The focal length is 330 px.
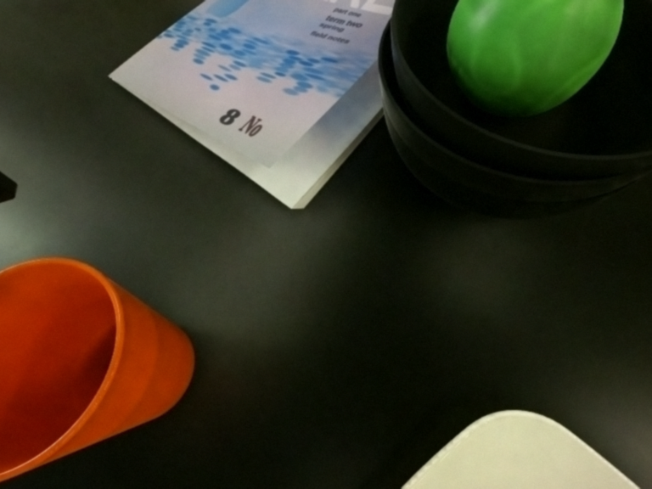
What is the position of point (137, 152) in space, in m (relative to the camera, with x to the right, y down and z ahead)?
(-0.148, -0.073, 0.276)

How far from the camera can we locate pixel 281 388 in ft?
0.624

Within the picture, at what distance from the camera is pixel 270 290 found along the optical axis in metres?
0.215

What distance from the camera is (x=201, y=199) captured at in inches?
9.83

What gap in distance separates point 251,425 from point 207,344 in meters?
0.054

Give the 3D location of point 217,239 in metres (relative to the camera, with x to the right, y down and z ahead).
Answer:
(-0.073, -0.003, 0.235)

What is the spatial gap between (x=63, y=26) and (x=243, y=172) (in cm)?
28.2

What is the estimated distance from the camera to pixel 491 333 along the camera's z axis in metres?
0.186

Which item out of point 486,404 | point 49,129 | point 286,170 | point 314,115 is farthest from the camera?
point 49,129

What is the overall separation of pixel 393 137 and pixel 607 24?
0.107 m

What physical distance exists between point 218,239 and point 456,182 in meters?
0.160

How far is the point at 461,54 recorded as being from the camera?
6.41 inches

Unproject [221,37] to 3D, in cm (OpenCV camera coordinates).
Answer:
(-8.6, -17.2, 28.4)

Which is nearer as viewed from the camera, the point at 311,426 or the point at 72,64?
the point at 311,426

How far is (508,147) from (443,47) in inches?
5.08

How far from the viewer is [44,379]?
0.174 m

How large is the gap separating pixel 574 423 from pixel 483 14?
210 millimetres

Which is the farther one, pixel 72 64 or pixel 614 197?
pixel 72 64

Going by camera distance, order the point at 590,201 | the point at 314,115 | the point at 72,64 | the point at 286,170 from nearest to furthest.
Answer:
the point at 590,201
the point at 314,115
the point at 286,170
the point at 72,64

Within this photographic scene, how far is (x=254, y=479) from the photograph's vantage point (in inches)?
6.87

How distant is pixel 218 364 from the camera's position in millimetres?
201

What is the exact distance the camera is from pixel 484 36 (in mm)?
148

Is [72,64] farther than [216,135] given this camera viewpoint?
Yes
